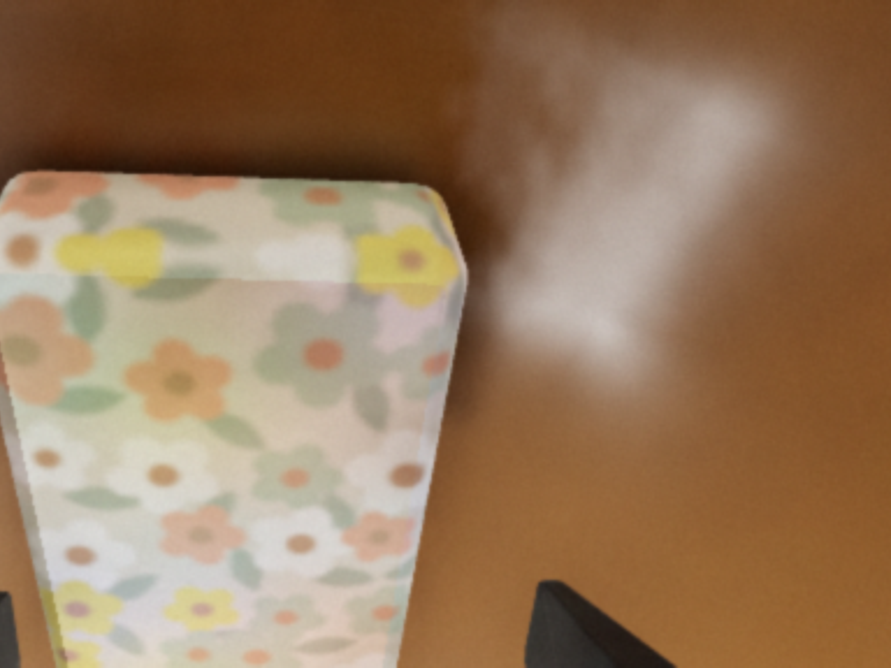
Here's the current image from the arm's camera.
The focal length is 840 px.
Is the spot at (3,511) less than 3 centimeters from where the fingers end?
No.
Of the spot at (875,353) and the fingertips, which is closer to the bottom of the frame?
The fingertips.
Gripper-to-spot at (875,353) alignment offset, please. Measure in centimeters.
9.0 centimeters right, then 2.6 centimeters up.
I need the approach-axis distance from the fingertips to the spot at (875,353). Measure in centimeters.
2.4 centimeters.
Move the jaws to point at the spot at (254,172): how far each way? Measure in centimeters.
0.2 centimeters left, then 5.6 centimeters up.
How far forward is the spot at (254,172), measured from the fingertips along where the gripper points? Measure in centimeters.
1.7 centimeters.
